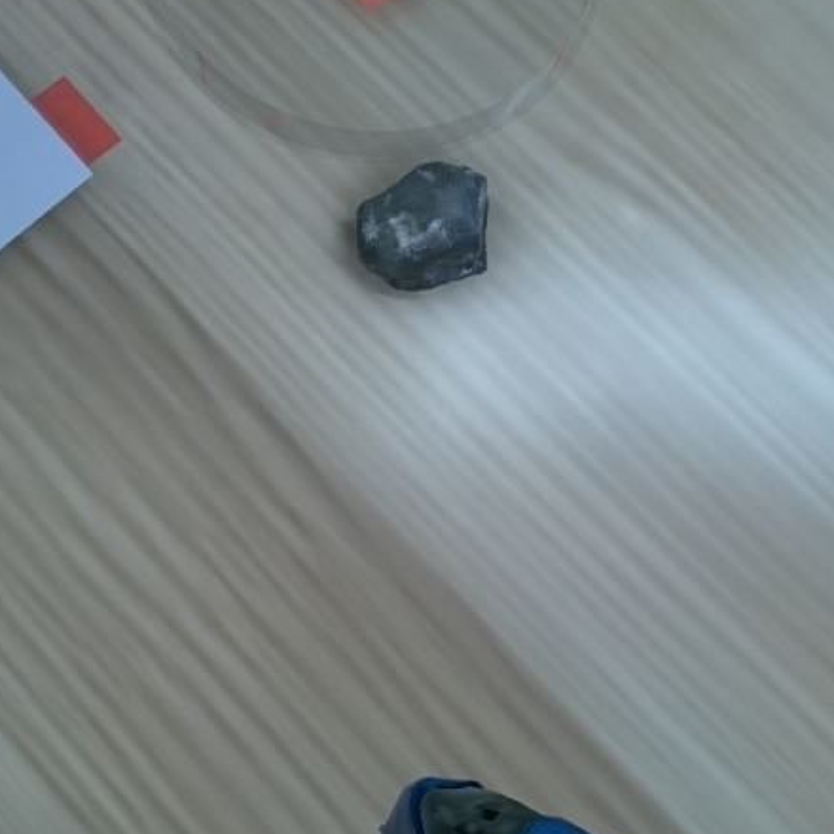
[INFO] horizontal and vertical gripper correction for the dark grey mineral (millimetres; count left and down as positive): -39, -43
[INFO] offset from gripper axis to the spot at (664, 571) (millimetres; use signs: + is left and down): -89, 18
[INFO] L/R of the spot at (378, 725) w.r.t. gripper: right
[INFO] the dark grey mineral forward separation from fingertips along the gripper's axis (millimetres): 107
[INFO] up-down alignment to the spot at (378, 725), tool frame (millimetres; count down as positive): 44
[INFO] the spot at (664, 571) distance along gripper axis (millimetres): 92
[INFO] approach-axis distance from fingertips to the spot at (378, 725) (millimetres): 79
